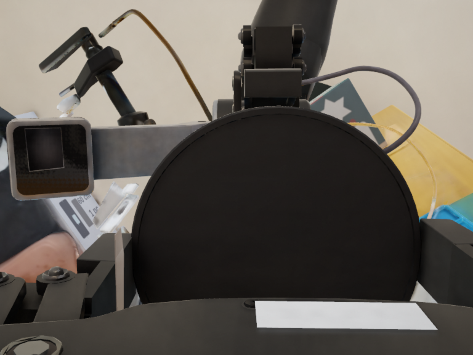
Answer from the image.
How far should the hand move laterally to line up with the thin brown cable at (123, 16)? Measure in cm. It comes to 11.5cm left.
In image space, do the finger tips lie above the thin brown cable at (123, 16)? No.
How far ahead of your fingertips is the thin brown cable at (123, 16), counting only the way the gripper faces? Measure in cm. It's 39.5cm.
